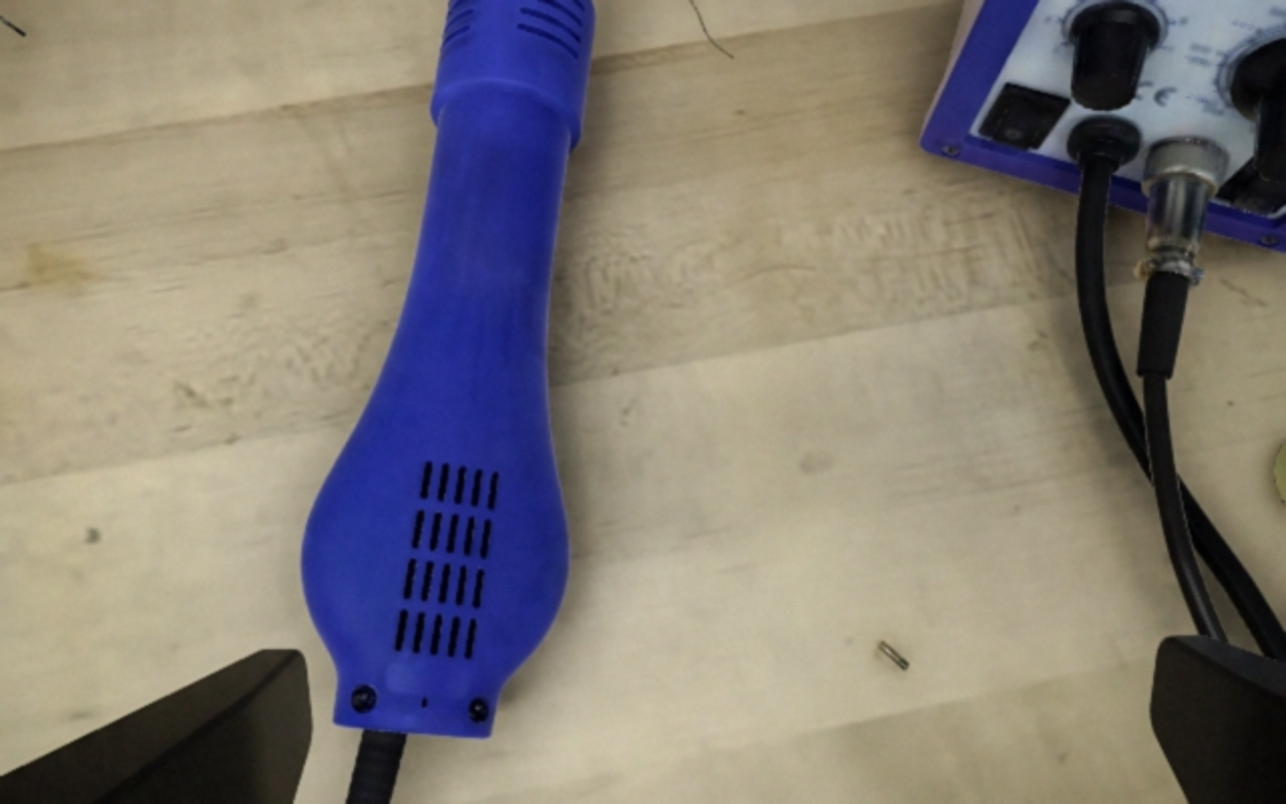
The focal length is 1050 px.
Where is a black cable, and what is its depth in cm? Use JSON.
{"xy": [1096, 224], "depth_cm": 24.8}
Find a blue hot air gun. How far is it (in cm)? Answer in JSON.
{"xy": [412, 523], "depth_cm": 20.9}
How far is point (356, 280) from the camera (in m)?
0.268
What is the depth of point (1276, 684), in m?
0.090
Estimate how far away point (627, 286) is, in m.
0.269
